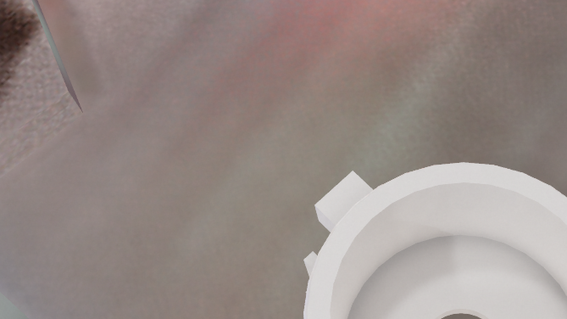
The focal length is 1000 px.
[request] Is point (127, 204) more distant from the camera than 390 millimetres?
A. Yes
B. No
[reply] B
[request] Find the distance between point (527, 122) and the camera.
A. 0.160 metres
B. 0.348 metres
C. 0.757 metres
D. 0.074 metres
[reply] A
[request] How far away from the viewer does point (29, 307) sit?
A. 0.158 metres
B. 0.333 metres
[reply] A
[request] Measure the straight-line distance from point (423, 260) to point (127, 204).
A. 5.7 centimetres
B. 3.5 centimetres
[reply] A
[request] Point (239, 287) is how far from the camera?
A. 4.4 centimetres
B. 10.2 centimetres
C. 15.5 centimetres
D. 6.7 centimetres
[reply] C
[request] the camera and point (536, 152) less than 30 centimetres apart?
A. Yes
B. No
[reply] A
